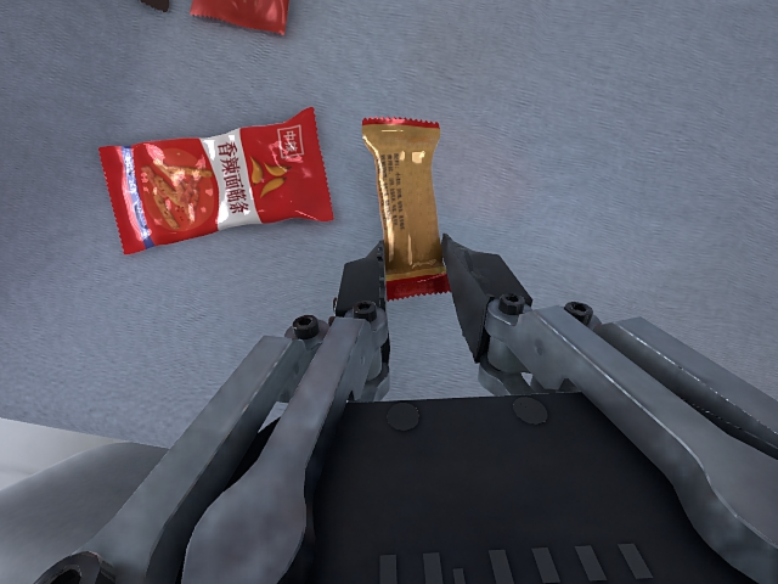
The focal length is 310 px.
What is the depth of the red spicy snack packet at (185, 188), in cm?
18.1
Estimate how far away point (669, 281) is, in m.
0.185
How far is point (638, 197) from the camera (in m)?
0.184
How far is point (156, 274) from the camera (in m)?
0.186
